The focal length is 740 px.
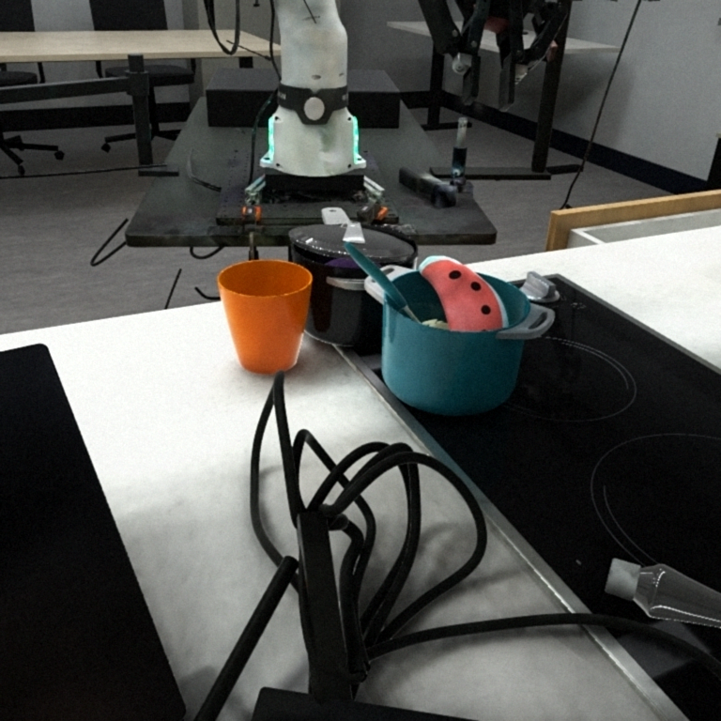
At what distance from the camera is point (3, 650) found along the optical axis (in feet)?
1.070

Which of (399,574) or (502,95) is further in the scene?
(502,95)

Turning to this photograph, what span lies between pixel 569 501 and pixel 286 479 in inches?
8.22

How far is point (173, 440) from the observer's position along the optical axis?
1.768 ft

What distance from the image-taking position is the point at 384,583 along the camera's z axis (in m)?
0.414

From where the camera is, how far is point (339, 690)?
0.333m

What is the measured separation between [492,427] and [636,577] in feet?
0.593

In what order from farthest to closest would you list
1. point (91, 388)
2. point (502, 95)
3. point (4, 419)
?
1. point (502, 95)
2. point (91, 388)
3. point (4, 419)

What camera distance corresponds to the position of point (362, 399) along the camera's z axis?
1.956 ft

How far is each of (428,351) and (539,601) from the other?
19.2 centimetres

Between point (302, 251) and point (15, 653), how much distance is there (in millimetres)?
444

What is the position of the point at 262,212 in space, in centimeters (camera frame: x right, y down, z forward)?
(-16.3, -24.6, 122.6)

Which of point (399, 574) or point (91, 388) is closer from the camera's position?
point (399, 574)

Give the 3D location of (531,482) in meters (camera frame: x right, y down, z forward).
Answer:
(0.117, 0.083, 0.503)

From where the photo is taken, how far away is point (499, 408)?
582 millimetres

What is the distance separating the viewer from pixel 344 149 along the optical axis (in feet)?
4.181

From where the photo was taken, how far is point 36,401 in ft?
1.349
